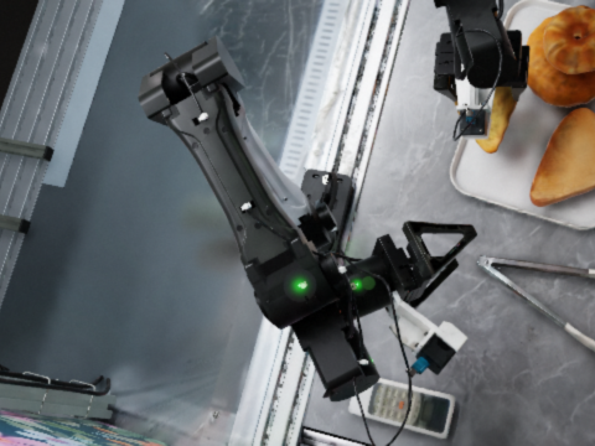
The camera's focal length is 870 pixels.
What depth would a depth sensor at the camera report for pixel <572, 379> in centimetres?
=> 109.5 centimeters
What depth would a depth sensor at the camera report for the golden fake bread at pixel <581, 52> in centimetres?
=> 112.2 centimeters
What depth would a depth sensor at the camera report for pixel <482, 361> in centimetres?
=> 113.2 centimeters
